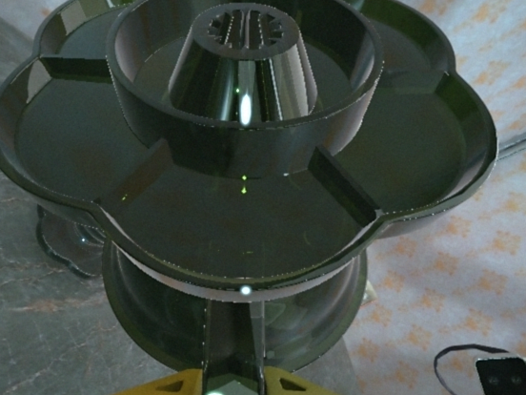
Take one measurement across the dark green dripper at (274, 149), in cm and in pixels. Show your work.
True size ≈ 12.6 cm
Edge pixels: (102, 272), (442, 32)
Size in the image = √((442 - 102)² + (272 - 32)²) = 416 px
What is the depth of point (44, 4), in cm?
34.5
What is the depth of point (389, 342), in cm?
79.8
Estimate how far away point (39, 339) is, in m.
0.24
